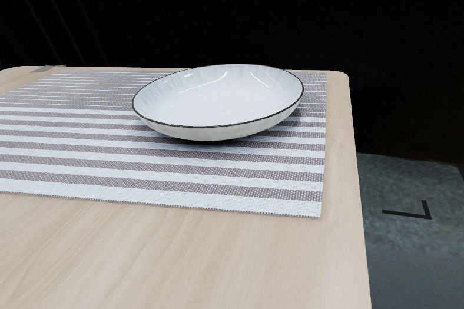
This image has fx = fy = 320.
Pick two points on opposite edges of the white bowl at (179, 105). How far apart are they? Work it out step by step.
Real size ≈ 17.5 cm
Edges: (133, 110), (302, 94)
Size in pixels = √((302 - 133)² + (110 - 94)²) = 170 px
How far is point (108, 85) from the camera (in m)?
0.464
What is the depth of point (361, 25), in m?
1.243
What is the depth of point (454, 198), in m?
1.202
